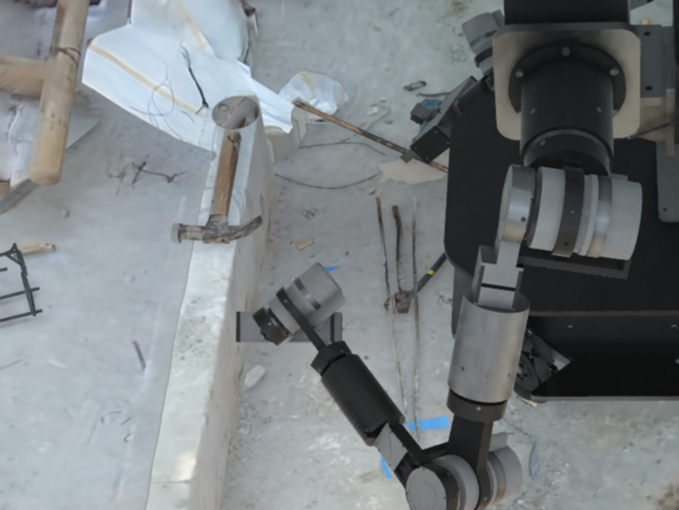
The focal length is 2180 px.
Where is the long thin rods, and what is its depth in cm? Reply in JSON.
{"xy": [417, 325], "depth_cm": 352.7}
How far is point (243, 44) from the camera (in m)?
4.02
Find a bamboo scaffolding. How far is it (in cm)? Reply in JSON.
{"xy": [31, 76], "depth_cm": 392.1}
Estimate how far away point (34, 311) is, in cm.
362.8
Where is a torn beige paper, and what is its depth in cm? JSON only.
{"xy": [400, 169], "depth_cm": 380.0}
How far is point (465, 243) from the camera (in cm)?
322.2
